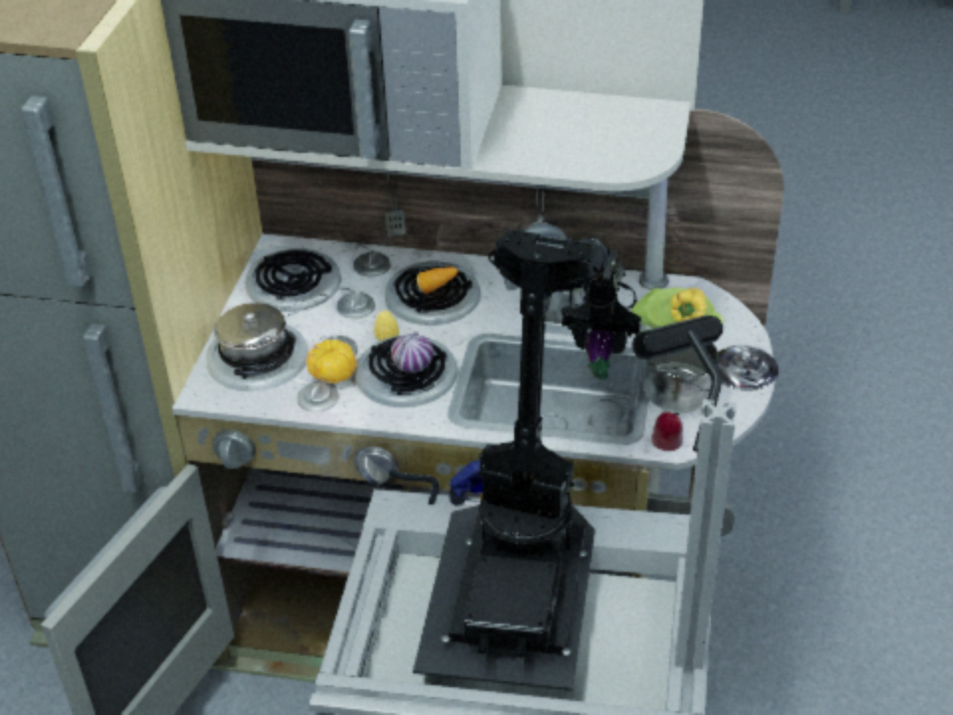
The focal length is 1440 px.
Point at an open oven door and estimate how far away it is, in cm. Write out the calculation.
Position in the image: (153, 626)
Edges: (69, 705), (214, 549)
Span in pixels = √((214 − 69)² + (705 − 549)²) = 213 px
Physical span ≈ 29.7 cm
Distance from the camera = focal length × physical span ÷ span in pixels = 1440 × 29.7 ÷ 213 = 200.8 cm
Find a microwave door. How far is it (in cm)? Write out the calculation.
Position in the image: (239, 46)
Edges: (175, 79), (385, 79)
Span in pixels = 385 − 175 = 210 px
Physical span ≈ 26.2 cm
Distance from the camera = focal length × physical span ÷ span in pixels = 1440 × 26.2 ÷ 210 = 179.7 cm
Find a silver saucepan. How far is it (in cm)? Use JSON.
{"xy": [241, 354], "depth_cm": 187.5}
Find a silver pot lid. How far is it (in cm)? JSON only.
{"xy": [735, 372], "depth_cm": 191.2}
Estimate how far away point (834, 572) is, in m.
2.374
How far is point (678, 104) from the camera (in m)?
1.891
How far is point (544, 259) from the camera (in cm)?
143.8
